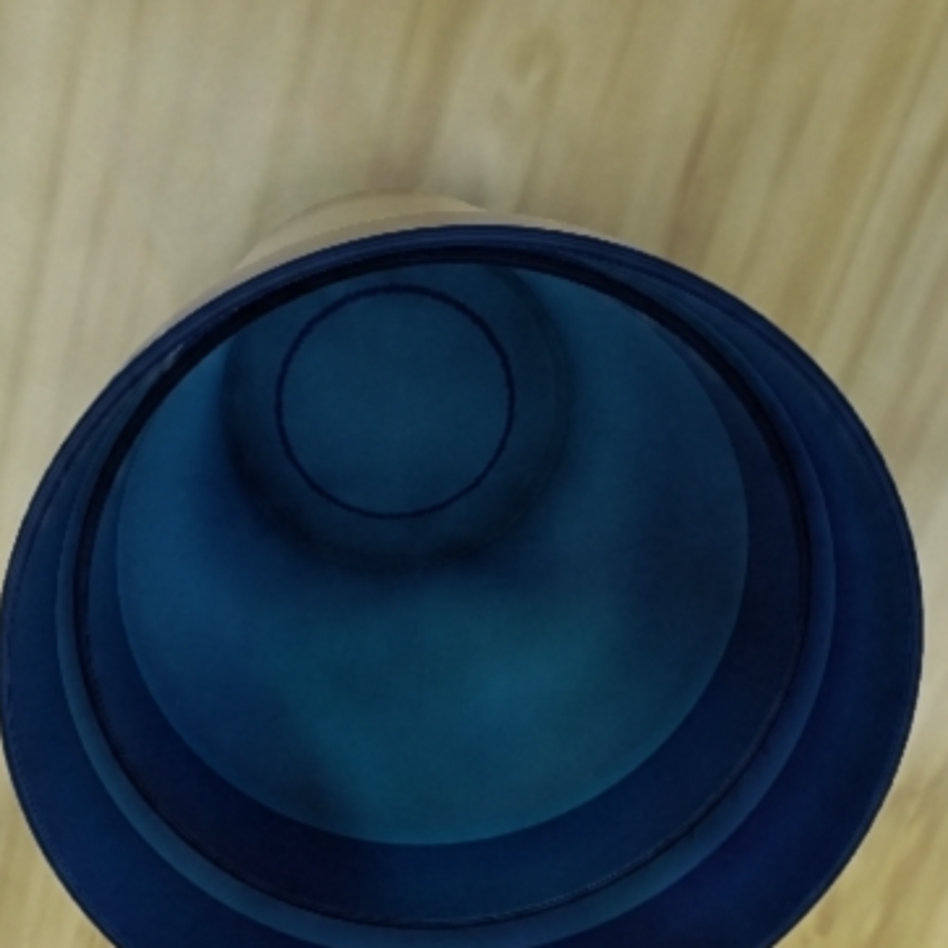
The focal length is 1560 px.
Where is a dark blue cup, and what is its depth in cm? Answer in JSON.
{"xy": [876, 596], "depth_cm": 14.7}
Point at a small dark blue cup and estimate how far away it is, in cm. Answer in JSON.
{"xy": [502, 500], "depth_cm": 24.1}
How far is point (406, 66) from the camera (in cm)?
23.3
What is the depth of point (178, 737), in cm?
17.8
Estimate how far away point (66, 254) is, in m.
0.242
